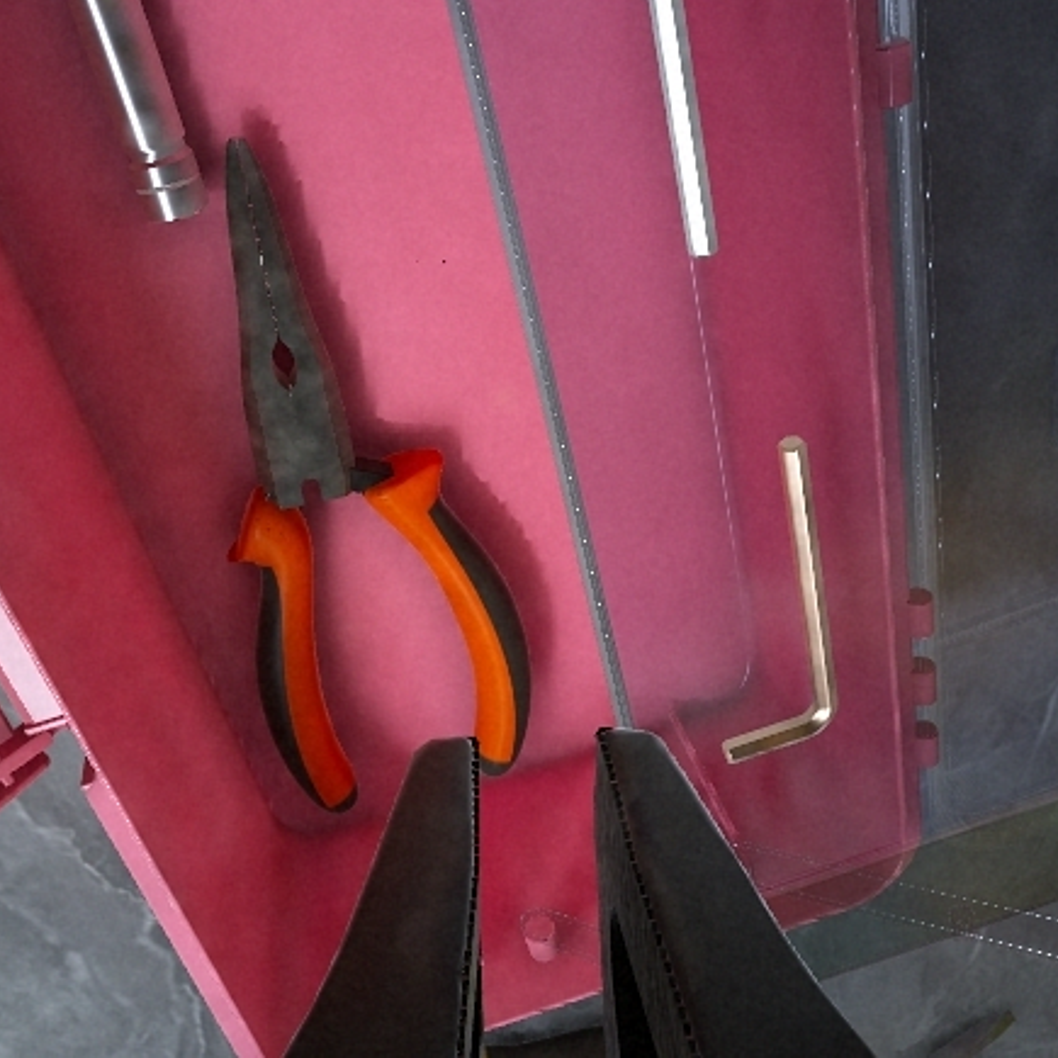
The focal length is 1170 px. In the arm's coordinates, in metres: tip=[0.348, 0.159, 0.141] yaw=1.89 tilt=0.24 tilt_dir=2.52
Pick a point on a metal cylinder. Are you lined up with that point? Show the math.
Metal cylinder: at (144, 105)
Spot straight below the gripper: (358, 235)
Offset right in the image ≈ -0.037 m
Offset up in the image ≈ 0.030 m
Image right, in the arm's axes = (cos(yaw), sin(yaw)) = (cos(1.89), sin(1.89)) = (-0.314, 0.949)
Image up, in the arm's axes = (-sin(yaw), cos(yaw)) = (-0.949, -0.314)
Move = offset right × image right + offset up × image up = -0.037 × (-0.314, 0.949) + 0.030 × (-0.949, -0.314) = (-0.017, -0.045) m
New position = tip + move = (0.348, 0.159) + (-0.017, -0.045) = (0.331, 0.114) m
Length of the move = √((-0.017)² + (-0.045)²) = 0.048 m
Lined up (within 0.02 m)? 0.048 ≥ 0.02, so no
